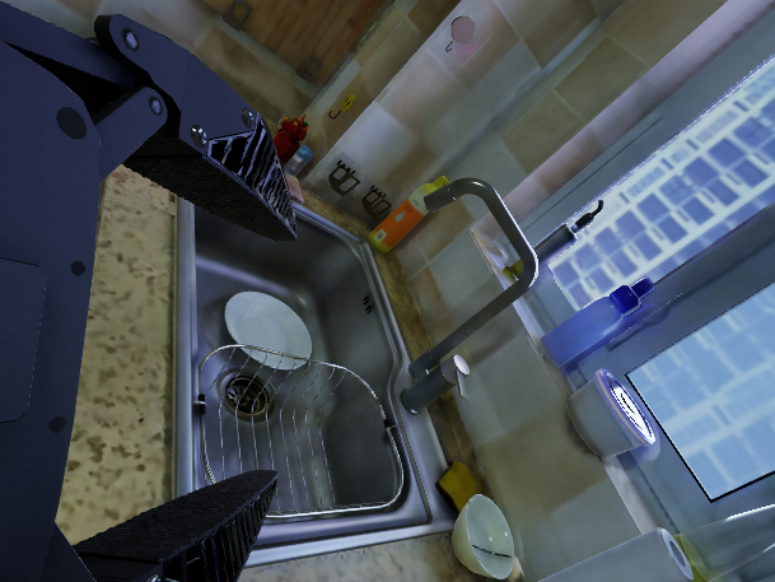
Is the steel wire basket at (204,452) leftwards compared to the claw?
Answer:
yes
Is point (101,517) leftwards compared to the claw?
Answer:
yes
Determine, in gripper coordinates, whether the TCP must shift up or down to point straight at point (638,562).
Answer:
It's down in the gripper's frame.
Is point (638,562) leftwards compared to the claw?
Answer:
no
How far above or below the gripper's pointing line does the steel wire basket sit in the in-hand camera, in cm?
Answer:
I'd say 10.0 centimetres down.
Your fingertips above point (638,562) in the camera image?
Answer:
Yes.
